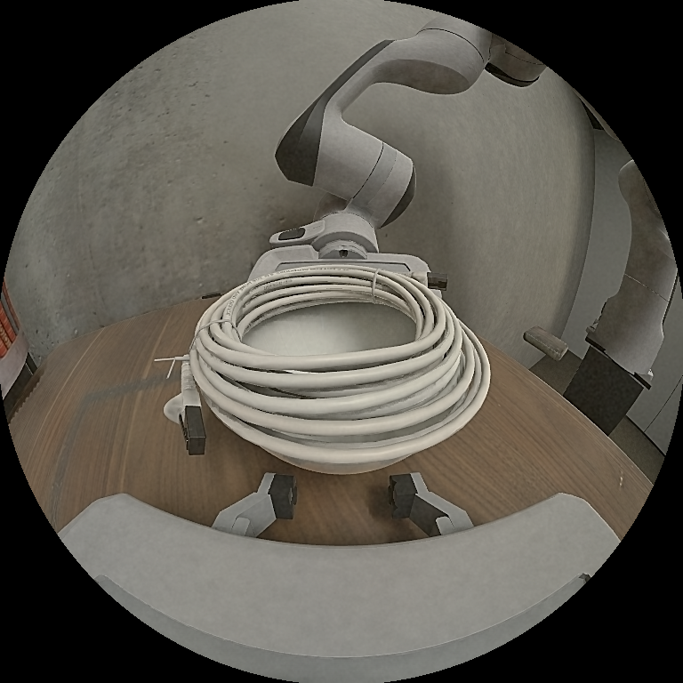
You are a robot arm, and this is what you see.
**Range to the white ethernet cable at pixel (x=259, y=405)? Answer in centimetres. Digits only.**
6.7

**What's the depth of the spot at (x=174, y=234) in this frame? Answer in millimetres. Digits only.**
302

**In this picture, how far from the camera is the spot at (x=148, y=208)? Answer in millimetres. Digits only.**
257

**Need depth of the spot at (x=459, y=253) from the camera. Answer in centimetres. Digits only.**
58.4

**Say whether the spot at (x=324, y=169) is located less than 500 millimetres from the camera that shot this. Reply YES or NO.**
YES

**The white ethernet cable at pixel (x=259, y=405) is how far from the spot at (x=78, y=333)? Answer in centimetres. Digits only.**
55.2

